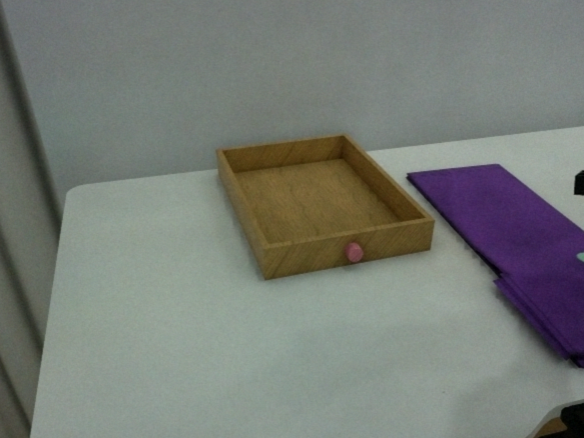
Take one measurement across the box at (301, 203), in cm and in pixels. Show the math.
Real size ≈ 21.9 cm
Edges: (236, 215), (400, 185)
Size in pixels = √((400 - 236)² + (215 - 185)²) = 167 px
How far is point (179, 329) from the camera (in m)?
0.57
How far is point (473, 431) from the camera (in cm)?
46.0
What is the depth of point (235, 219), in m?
0.75
